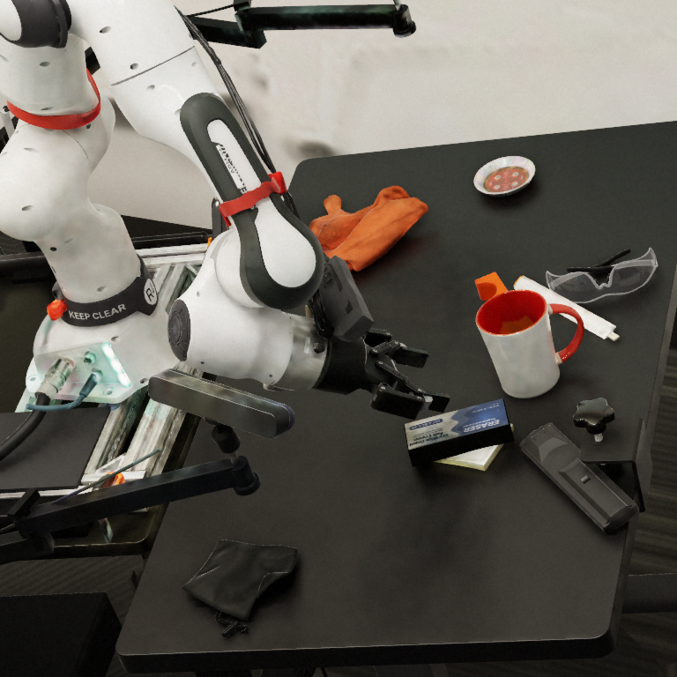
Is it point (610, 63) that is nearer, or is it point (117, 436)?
point (117, 436)

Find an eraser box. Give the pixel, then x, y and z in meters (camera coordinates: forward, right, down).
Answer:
[433, 436], at (3.122, 0.115, 0.119)

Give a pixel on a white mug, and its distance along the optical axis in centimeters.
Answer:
[523, 360], 314.7 centimeters

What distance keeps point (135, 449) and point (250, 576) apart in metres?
0.355

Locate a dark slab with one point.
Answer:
[583, 487]

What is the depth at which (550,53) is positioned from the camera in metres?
4.211

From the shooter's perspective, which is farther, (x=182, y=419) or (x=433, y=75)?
(x=433, y=75)

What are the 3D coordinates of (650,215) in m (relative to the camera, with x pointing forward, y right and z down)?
(3.421, 0.415, -0.163)

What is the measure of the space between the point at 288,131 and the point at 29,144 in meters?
1.543

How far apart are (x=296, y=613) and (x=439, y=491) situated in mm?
239

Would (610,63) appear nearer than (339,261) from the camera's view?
No

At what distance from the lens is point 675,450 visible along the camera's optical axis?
170.34 inches

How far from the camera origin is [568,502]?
9.910 feet

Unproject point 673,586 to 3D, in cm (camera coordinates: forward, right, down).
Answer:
(397.7, 51.7, 38.3)

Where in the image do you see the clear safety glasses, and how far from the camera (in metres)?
(577, 280), 3.295 metres

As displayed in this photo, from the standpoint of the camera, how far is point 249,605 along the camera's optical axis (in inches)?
118.39

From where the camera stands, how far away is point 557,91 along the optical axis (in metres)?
4.260

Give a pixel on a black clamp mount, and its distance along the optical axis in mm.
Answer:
(606, 433), 3027 mm

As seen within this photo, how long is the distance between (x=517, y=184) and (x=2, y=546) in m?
0.988

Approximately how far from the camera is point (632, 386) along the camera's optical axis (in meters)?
3.154

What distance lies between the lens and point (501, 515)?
3034 mm

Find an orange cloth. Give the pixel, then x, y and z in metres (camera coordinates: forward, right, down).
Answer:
(335,232), at (3.536, -0.004, -0.146)

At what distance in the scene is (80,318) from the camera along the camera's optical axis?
336.5cm
